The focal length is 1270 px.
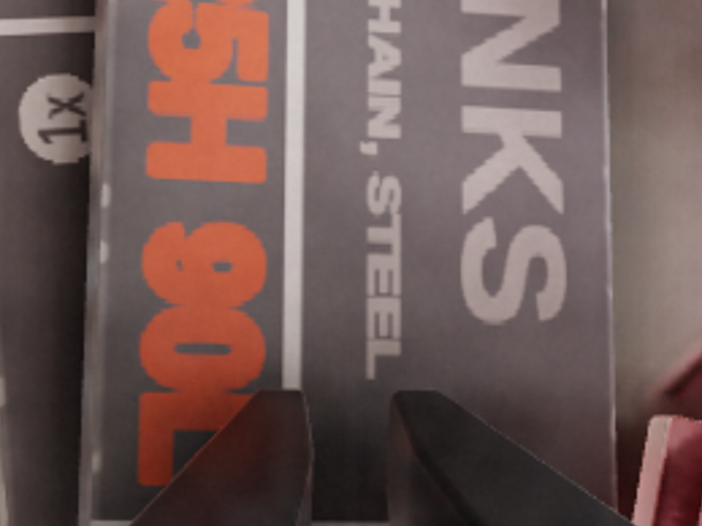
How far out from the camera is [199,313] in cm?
11.3

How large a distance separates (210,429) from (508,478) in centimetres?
3.3

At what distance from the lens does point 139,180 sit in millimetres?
113

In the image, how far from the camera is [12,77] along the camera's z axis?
0.402ft

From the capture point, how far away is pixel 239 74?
11.6 cm

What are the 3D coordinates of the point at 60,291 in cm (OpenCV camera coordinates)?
(-2.8, 0.3, 12.2)

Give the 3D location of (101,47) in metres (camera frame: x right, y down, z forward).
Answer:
(-0.023, -0.020, 0.115)

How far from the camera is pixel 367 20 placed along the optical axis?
0.12m

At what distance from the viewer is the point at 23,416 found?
0.12 meters

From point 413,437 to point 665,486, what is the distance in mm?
45

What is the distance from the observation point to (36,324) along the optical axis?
121mm

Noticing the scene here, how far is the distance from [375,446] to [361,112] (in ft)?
0.10

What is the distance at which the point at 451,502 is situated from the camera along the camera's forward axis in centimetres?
8.6

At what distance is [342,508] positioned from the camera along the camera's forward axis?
115 millimetres

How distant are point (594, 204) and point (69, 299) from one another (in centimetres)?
5.1

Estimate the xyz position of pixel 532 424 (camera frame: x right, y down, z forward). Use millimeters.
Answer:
(16, 15, 121)
